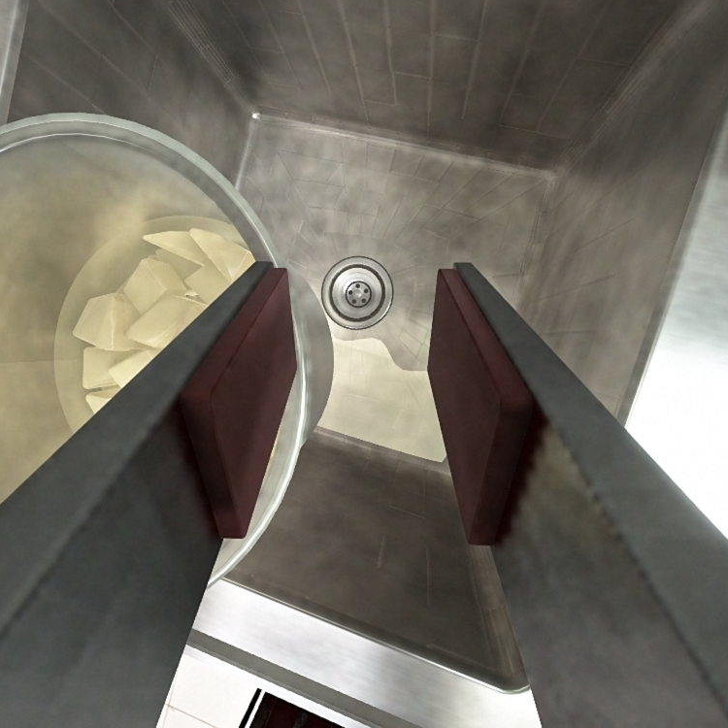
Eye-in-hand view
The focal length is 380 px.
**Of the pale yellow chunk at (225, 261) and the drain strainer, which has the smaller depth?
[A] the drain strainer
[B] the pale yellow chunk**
[B] the pale yellow chunk

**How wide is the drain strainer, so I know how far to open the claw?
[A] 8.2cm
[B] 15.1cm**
[A] 8.2cm

